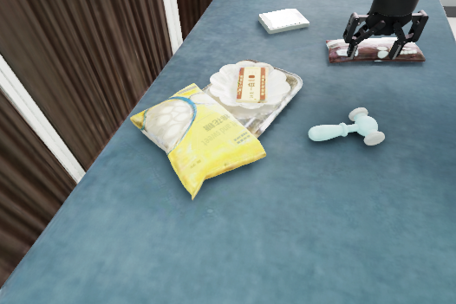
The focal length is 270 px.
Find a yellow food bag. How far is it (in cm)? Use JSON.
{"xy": [202, 139], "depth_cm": 49.8}
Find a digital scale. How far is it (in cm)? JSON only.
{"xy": [298, 21], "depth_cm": 81.4}
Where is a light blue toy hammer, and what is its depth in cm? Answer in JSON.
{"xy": [365, 121], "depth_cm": 50.5}
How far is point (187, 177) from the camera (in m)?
0.47
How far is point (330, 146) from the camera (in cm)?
51.8
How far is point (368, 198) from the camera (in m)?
0.44
